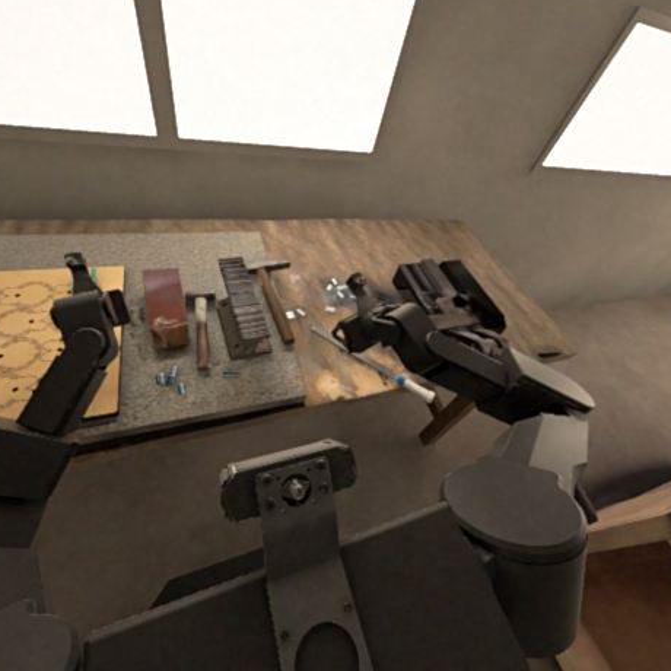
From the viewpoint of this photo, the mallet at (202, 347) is 75.8 cm away.
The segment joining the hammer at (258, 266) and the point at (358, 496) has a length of 119.1 cm.
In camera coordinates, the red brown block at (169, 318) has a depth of 73.6 cm.
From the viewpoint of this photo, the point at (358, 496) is 160.1 cm away.
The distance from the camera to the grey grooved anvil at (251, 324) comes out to 71.1 cm.
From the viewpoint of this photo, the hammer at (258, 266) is 95.6 cm away.
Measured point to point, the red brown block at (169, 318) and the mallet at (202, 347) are 9.1 cm apart.
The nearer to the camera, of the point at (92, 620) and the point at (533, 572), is the point at (533, 572).
